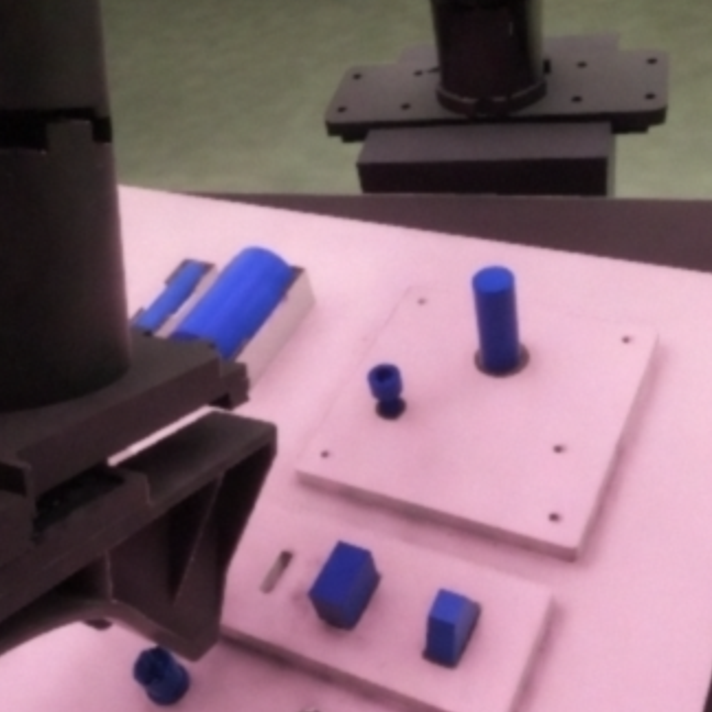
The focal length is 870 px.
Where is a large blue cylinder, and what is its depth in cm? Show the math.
Location: (253, 280)
Edges: (211, 285), (260, 327)
Size in pixels = √((260 − 211)² + (327 − 285)²) = 65 px
Physical size ≈ 2.8 cm
Depth = focal length × physical size ÷ size in pixels = 870 × 2.8 ÷ 65 = 37.5 cm
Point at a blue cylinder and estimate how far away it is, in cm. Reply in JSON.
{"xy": [495, 332], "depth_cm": 32.7}
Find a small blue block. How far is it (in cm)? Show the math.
Location: (352, 583)
Edges: (324, 619), (363, 549)
Size in pixels = √((363 − 324)² + (619 − 549)²) = 80 px
Physical size ≈ 2.6 cm
Depth = focal length × physical size ÷ size in pixels = 870 × 2.6 ÷ 80 = 28.3 cm
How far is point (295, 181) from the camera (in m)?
1.869
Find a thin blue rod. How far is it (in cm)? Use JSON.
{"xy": [185, 291], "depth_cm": 40.7}
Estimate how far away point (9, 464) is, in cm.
14.8
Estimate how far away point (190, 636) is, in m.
0.248
